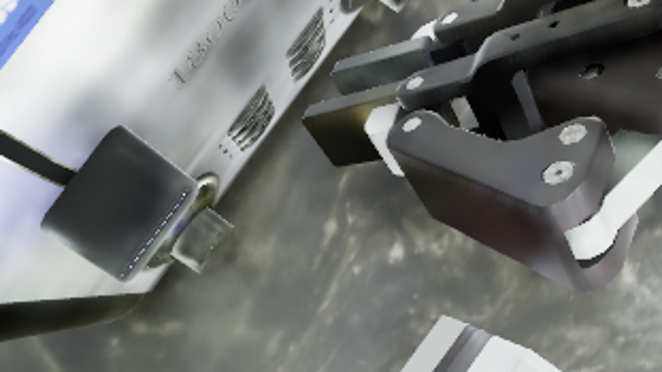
Q: Depth reading at the spot at pixel [299, 254] (m)? Format: JSON
A: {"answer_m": 0.307}
Q: From where the camera sits, does the spot at pixel [277, 98] lie nearer than the spot at pixel [196, 158]? Format: JSON
A: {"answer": false}
Q: Looking at this photo, what's the depth of the spot at pixel [452, 26] (m)? Format: JSON
A: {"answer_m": 0.179}
Q: How far apart are the spot at pixel [196, 158] and the spot at pixel [277, 98] in real space, point to point (m)? Format: JSON
A: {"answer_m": 0.060}
